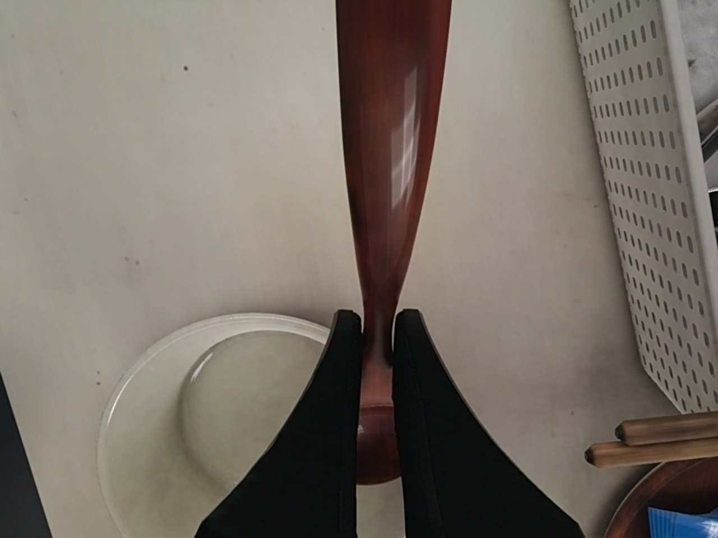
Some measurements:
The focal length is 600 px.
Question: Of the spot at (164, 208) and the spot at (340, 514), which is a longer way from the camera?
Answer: spot at (164, 208)

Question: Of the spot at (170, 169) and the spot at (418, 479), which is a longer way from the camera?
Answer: spot at (170, 169)

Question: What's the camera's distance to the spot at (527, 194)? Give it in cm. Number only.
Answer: 26.0

